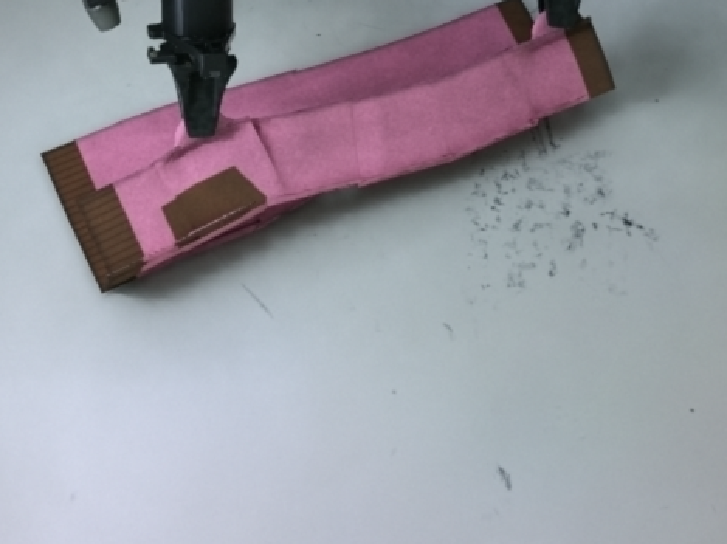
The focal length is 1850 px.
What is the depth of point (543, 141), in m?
1.628
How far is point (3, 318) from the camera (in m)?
1.572
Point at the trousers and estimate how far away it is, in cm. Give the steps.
Pixel: (433, 115)
Opposite edges: (69, 223), (592, 24)
Apparent size = √((592 − 69)² + (223 − 24)²) = 560 px
Physical size ≈ 47.2 cm
Depth = focal length × physical size / apparent size = 1850 × 47.2 / 560 = 155.9 cm
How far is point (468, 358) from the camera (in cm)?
154.5
